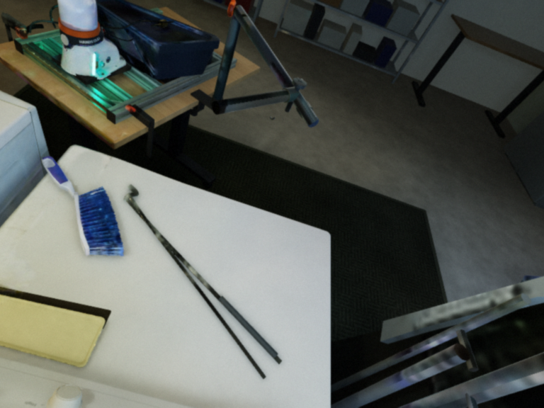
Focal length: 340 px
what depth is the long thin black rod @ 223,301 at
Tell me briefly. Around 728 millimeters.
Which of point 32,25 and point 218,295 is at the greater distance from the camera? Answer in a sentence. It would be point 32,25.
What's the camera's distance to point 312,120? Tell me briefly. 749 millimeters or so.
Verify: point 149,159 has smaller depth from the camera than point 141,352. nope
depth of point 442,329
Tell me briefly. 943 millimeters or so.
